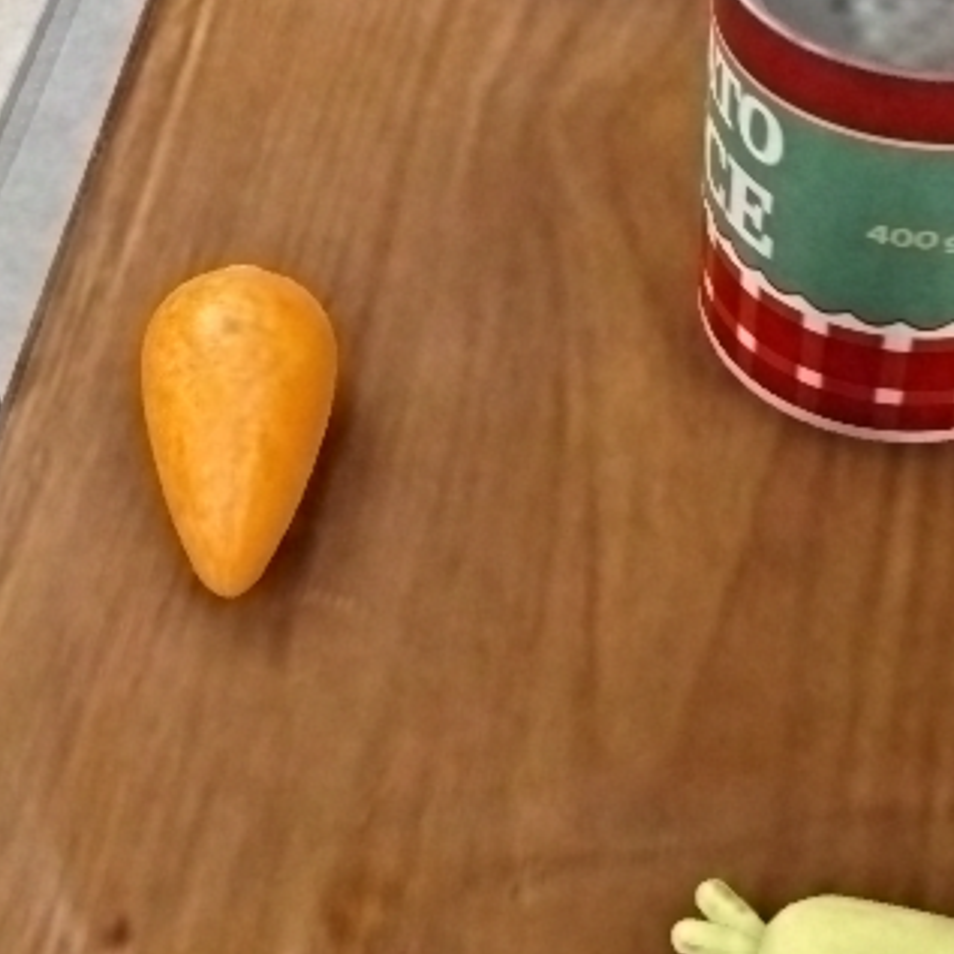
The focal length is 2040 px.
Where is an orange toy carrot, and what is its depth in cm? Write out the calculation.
Pixel: (269, 365)
Endpoints: (239, 265), (239, 595)
Span in pixels = 595 - 265 = 330 px
Real span: about 5.4 cm
Depth = focal length * real span / span in pixels = 2040 * 5.4 / 330 = 33.4 cm
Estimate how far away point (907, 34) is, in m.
0.29
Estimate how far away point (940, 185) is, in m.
0.29
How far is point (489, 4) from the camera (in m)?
0.41
